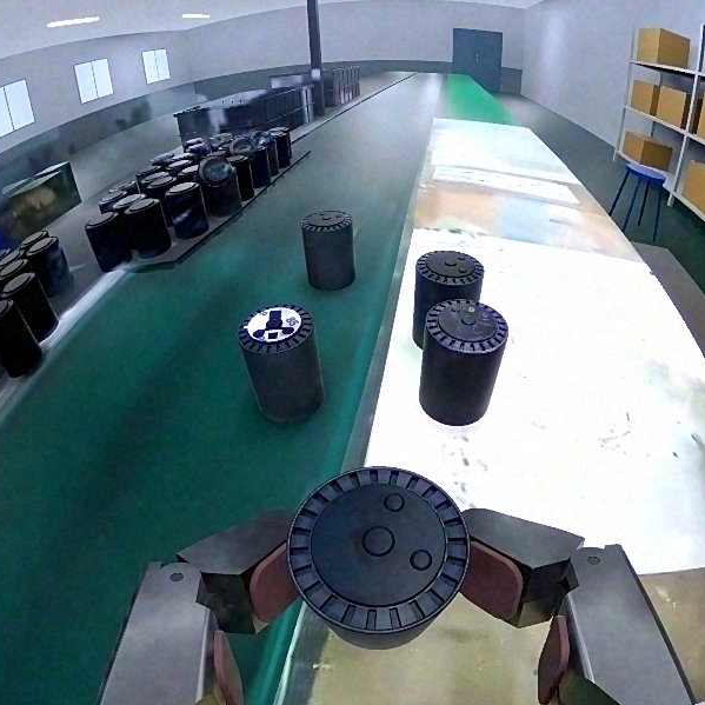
> Can you see whether the black cylinder located at column 360, row 583 or the white sheet located at column 494, row 183 is farther from the camera?
The white sheet is deeper.
> Can you see whether pixel column 626, row 613 or pixel column 358, row 393 is farther from the camera?
Pixel column 358, row 393 is deeper.
> Can you see whether pixel column 121, row 211 or pixel column 610, row 580 is farther from the camera?
Pixel column 121, row 211 is deeper.
> Can you see whether pixel column 185, row 313 or pixel column 154, row 201 is farther from the camera?
Pixel column 154, row 201 is deeper.
